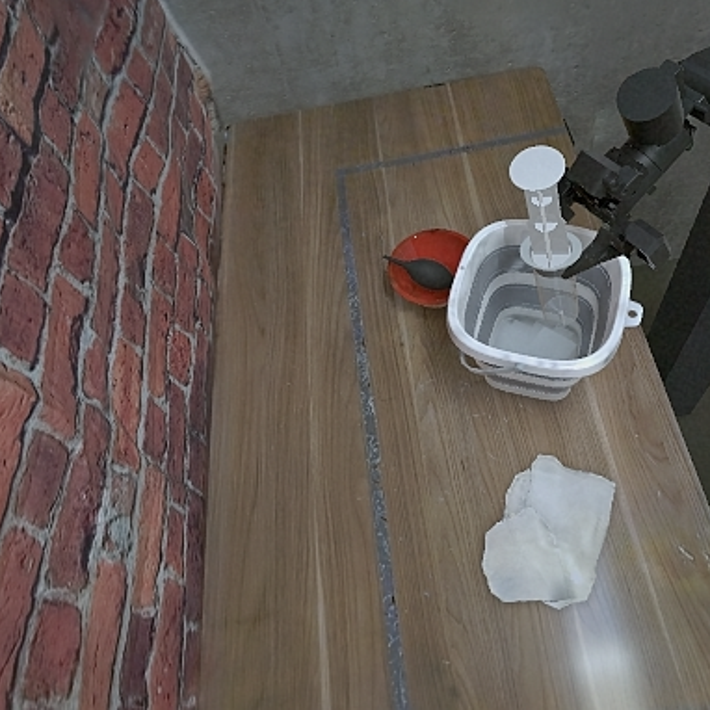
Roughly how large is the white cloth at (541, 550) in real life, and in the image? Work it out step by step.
Physical span ≈ 19.1 cm
Edges: (529, 599), (563, 466)
Span in pixels = √((563 - 529)² + (599 - 466)²) = 137 px
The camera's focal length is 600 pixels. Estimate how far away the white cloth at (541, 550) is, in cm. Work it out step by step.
Depth = focal length · physical span / span in pixels = 600 · 19.1 / 137 = 83.6 cm
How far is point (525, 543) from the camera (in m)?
0.837
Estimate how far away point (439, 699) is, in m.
0.774
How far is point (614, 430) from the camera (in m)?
0.925
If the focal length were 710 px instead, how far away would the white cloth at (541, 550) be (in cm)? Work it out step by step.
Depth = focal length · physical span / span in pixels = 710 · 19.1 / 137 = 99.0 cm
